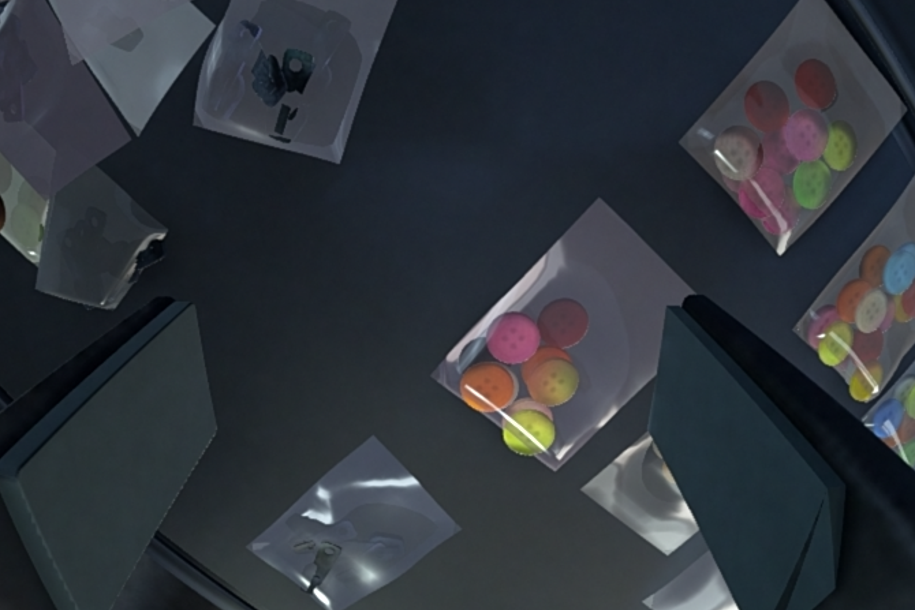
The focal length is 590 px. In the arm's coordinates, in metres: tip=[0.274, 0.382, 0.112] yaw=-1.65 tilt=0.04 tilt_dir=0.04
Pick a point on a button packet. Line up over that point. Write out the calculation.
Button packet: pixel (878, 314)
Where the gripper would land: (438, 244)
Error right in the image ≈ 0.143 m
Error up in the image ≈ -0.017 m
Image right, in the arm's axes = (cos(yaw), sin(yaw)) = (cos(-1.65), sin(-1.65)) = (-0.079, -0.997)
Image up, in the arm's axes = (-sin(yaw), cos(yaw)) = (0.997, -0.079)
Move = error right · image right + error up · image up = 0.143 · (-0.079, -0.997) + (-0.017) · (0.997, -0.079) = (-0.028, -0.141) m
Target = tip + move = (0.274, 0.382) + (-0.028, -0.141) = (0.246, 0.241) m
Distance to move = √((-0.028)² + (-0.141)²) = 0.144 m
Lined up already (within 0.02 m)? 0.144 ≥ 0.02, so no
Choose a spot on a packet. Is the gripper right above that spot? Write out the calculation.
Packet: pixel (328, 29)
Where the gripper would land: (438, 244)
Error right in the image ≈ -0.028 m
Error up in the image ≈ 0.060 m
Image right, in the arm's axes = (cos(yaw), sin(yaw)) = (cos(-1.65), sin(-1.65)) = (-0.079, -0.997)
Image up, in the arm's axes = (-sin(yaw), cos(yaw)) = (0.997, -0.079)
Move = error right · image right + error up · image up = -0.028 · (-0.079, -0.997) + 0.060 · (0.997, -0.079) = (0.062, 0.023) m
Target = tip + move = (0.274, 0.382) + (0.062, 0.023) = (0.336, 0.405) m
Distance to move = √(0.062² + 0.023²) = 0.066 m
Lined up (within 0.02 m)? 0.066 ≥ 0.02, so no
